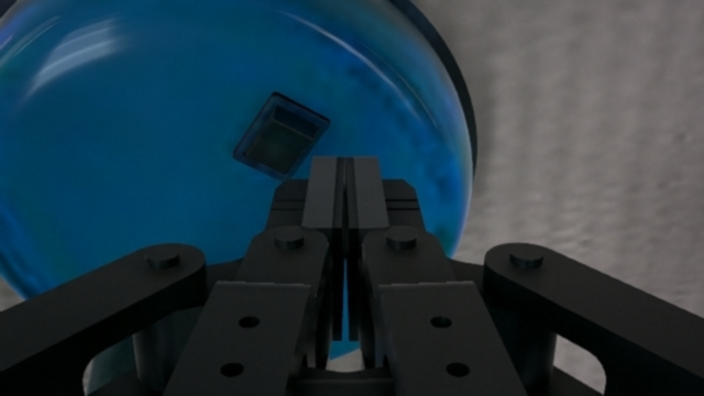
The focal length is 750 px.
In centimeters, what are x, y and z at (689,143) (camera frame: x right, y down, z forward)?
(9.6, -1.6, 21.5)

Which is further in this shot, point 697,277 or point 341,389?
point 697,277

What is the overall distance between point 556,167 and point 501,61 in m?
0.041

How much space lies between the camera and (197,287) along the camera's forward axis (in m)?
0.109

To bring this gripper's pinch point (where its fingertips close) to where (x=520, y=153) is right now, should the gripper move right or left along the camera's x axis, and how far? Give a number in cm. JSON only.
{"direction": "right", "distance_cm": 5.0}

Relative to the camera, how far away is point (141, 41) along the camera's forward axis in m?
0.163

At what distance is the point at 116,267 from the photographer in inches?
4.27

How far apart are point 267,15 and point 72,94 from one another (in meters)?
0.049

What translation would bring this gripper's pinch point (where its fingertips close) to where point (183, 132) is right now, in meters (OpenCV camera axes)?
(-0.039, -0.019, 0.024)

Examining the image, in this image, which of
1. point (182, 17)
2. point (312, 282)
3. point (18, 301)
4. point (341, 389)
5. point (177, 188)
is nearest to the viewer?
point (341, 389)

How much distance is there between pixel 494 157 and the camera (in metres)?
0.217

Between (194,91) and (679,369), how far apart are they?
12.0 cm

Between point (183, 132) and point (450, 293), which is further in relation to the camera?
point (183, 132)

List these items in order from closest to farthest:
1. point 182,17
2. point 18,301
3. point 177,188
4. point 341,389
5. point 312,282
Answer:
point 341,389, point 312,282, point 182,17, point 177,188, point 18,301

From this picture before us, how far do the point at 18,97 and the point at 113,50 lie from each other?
0.027 meters

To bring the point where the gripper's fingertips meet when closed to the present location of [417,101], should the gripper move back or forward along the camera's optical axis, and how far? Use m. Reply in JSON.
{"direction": "forward", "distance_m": 0.021}

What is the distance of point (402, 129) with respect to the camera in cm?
17.9

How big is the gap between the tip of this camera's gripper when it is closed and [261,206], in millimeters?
44

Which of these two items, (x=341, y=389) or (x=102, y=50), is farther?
(x=102, y=50)

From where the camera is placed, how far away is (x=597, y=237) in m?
0.237

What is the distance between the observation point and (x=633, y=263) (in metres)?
0.245

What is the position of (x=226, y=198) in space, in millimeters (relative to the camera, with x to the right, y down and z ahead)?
(-32, 0, 191)

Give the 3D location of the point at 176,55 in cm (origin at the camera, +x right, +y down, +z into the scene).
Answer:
(-3.8, -3.1, 16.5)

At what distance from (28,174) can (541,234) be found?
149 millimetres

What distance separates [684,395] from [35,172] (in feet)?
0.505

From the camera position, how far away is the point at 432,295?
92mm

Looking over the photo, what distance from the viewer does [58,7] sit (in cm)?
16.2
